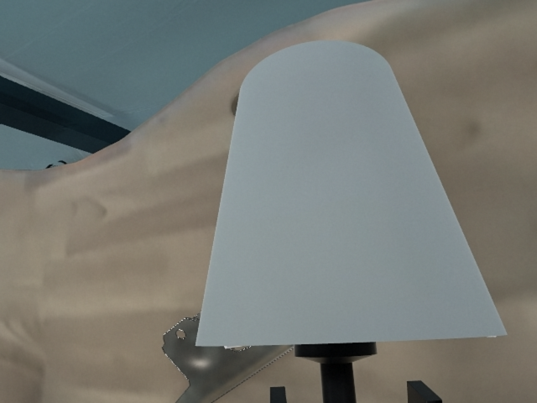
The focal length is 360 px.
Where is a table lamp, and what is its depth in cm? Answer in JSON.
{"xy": [325, 264], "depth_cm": 14.4}
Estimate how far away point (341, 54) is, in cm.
20.8
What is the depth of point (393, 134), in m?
0.184
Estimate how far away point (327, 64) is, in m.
0.203
